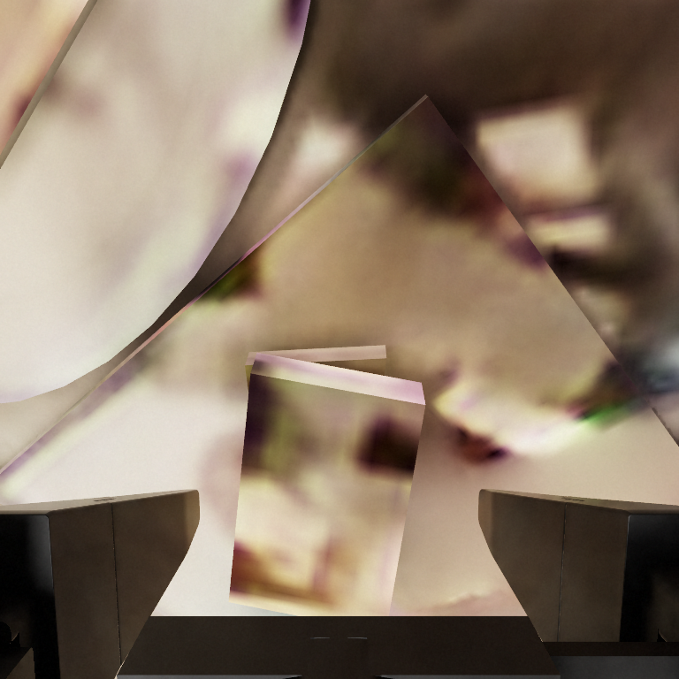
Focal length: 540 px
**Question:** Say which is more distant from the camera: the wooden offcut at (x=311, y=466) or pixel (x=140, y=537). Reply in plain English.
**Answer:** Comparing pixel (x=140, y=537) and the wooden offcut at (x=311, y=466), the more distant object is the wooden offcut at (x=311, y=466).

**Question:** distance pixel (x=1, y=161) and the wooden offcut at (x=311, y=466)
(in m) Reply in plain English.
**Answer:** Going straight from pixel (x=1, y=161) to the wooden offcut at (x=311, y=466) covers 0.131 meters.

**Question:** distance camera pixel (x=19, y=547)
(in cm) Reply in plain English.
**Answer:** The camera is separated from pixel (x=19, y=547) by 9.4 centimeters.

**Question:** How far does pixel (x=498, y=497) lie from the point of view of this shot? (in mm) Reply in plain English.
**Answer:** The estimated depth of pixel (x=498, y=497) from the camera is 146 millimeters.

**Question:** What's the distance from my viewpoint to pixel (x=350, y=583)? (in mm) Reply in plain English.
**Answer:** Along the camera's viewing axis, pixel (x=350, y=583) is 201 millimeters out.

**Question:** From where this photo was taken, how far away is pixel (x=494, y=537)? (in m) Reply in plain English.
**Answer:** The z-distance from the camera to pixel (x=494, y=537) is 0.149 meters.

